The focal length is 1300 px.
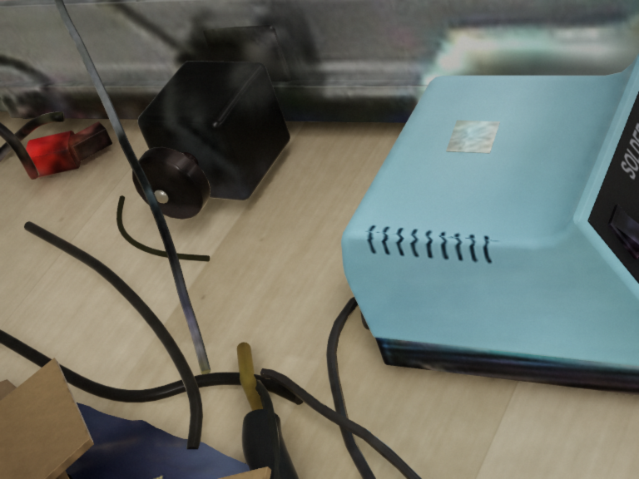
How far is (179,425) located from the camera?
0.578 metres

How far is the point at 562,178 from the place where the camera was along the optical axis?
506 mm

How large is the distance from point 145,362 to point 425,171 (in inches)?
6.84

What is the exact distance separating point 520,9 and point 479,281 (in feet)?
0.546

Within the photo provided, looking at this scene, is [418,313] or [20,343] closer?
[418,313]

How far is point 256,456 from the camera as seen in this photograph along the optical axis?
1.721 ft

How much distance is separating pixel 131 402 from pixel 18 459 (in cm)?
12.1

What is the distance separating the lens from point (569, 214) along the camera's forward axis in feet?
1.572

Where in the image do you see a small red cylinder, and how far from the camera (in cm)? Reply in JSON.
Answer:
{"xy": [63, 157], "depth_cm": 75.7}

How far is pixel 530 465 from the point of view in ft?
1.663

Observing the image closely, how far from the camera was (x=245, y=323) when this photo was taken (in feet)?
2.031

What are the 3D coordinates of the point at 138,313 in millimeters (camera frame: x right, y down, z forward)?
(-90, 37, 647)

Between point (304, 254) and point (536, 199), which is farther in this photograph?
point (304, 254)

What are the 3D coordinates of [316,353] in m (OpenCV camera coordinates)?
(-0.001, 0.052, 0.589)

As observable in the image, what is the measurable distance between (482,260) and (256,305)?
16.0 cm

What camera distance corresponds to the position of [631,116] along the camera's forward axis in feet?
1.669

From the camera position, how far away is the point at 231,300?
63.5cm
